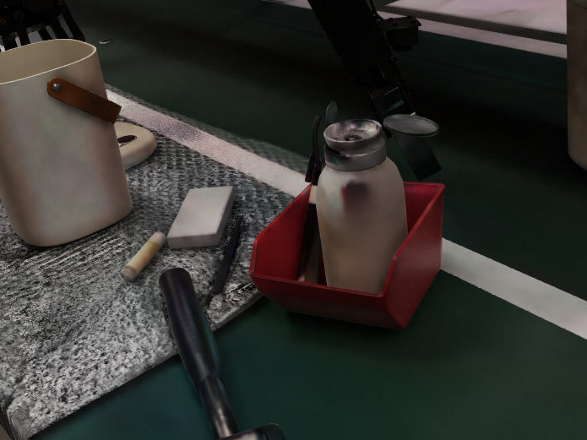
Check which of the cream container located at 57,182 and the red plastic tray located at 279,245 is farther from the camera.
My answer is the cream container.
Check which of the thin black tweezers located at 223,268 and the spot at 301,70 is farther from the camera.
My answer is the spot at 301,70.
Check which of the cream stick located at 156,240 and the off-white bottle located at 361,151 is farther from the camera.
My answer is the cream stick.
Check which of the spot at 279,283 and the spot at 149,143 is farther from the camera.
My answer is the spot at 149,143.
Check which of the spot at 143,6 and the spot at 252,153 is farther from the camera.
My answer is the spot at 143,6.
Check which of the spot at 162,339 and the spot at 108,47 is farther from the camera.
My answer is the spot at 108,47.
Give me the direct distance from the thin black tweezers located at 223,268 to the cream container located at 57,182.
Roughly 0.171 m.
